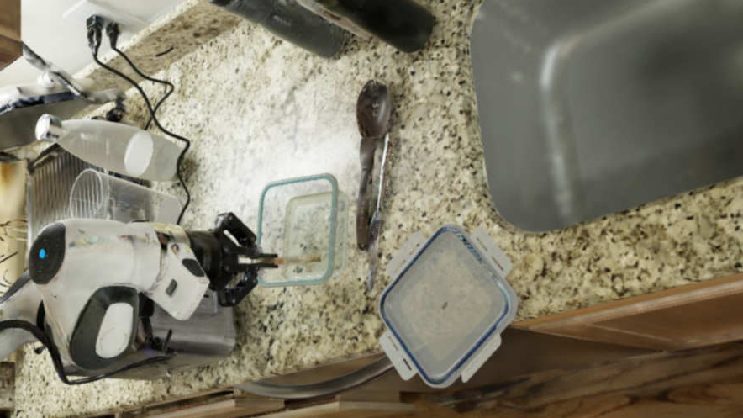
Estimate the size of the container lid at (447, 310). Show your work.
Actual size ≈ 21.6 cm
Edges: (447, 223), (447, 385)
Size in the image = 385 − 223 = 162 px
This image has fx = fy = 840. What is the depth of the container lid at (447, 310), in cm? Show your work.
Depth = focal length × actual size / size in the image = 840 × 21.6 / 162 = 112.0 cm
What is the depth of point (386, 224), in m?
1.212
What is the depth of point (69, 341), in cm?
95.7
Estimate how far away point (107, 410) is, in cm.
159.6
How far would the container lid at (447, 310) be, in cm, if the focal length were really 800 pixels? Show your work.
Depth = focal length × actual size / size in the image = 800 × 21.6 / 162 = 106.7 cm
